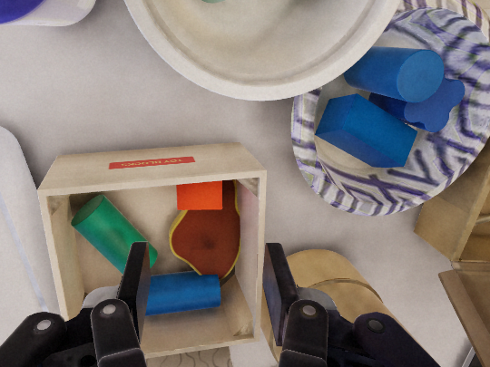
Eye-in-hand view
Input: Relative to the gripper's current aim, how far over and up or down is the blue block at column 426, row 67 in cm? Round it. Say it as you would aloud.
Output: Right by thirteen centimetres; up by seven centimetres.
Input: How much approach distance remains between the fingertips and the blue cylinder at column 204, row 291 in cm? Round it. Say it as you would aloud.
Output: Nine centimetres.
Input: Estimate the vertical offset, in the tool frame, from the end-effector axis to the blue cylinder at column 204, row 291. [cm] Round it. Say it as you would aloud.
Output: Down by nine centimetres.
Input: What distance separates the blue block at column 426, row 67 from the camera in cm? Round it. Say it as you would aloud.
Output: Twenty-two centimetres.
